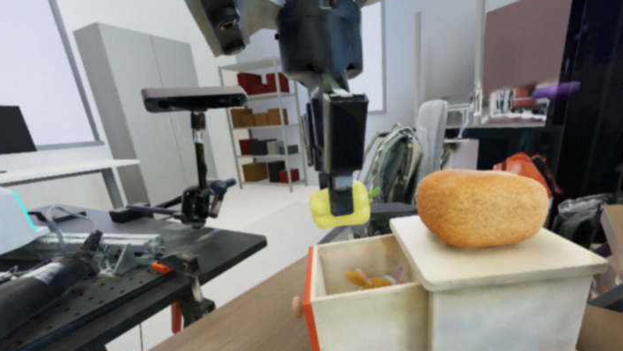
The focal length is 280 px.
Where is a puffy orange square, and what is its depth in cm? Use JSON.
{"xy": [492, 193], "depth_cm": 22.9}
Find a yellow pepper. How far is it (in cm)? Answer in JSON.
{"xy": [322, 213], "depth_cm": 26.4}
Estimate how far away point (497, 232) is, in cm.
23.7
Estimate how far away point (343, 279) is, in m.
0.350
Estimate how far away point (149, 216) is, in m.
0.782
